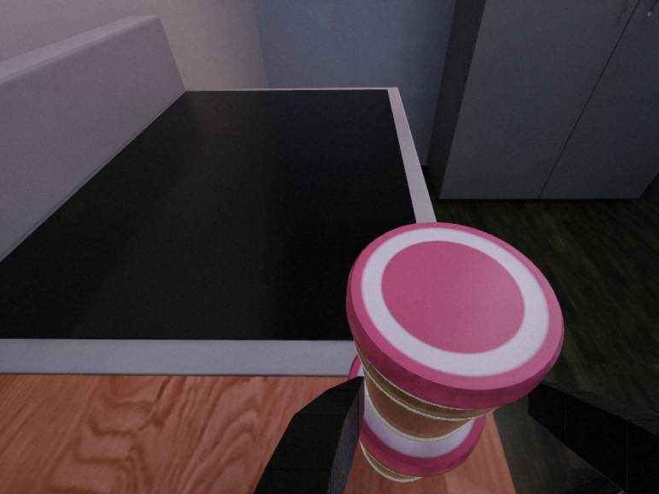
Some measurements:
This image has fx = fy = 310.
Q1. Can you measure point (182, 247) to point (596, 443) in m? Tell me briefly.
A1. I'd say 0.423 meters.

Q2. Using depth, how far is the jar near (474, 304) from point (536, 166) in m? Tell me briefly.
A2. It's about 1.962 meters.

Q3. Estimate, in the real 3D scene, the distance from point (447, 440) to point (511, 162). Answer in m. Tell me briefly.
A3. They're about 1.861 meters apart.

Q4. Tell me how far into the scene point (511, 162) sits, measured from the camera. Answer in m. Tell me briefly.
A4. It's 1.657 meters away.

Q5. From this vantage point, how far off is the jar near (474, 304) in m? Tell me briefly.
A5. 0.113 meters, roughly.

